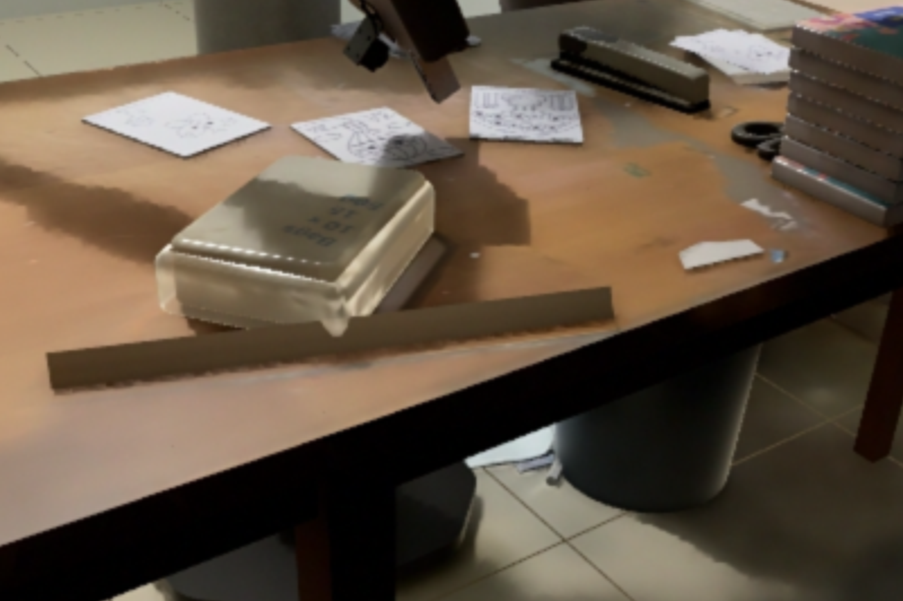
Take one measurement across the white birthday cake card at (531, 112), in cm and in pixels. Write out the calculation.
Physical size ≈ 9.5 cm
Opposite edges: (469, 110), (579, 115)
Size in pixels = sqrt((579 - 469)^2 + (115 - 110)^2) = 110 px
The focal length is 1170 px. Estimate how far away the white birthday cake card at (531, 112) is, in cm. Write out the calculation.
Depth = focal length * physical size / size in pixels = 1170 * 9.5 / 110 = 101.0 cm
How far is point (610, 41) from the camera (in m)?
1.089
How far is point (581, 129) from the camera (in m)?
0.980
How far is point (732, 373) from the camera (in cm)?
176.8
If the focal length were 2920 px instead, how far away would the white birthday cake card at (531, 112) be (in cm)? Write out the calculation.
Depth = focal length * physical size / size in pixels = 2920 * 9.5 / 110 = 252.2 cm
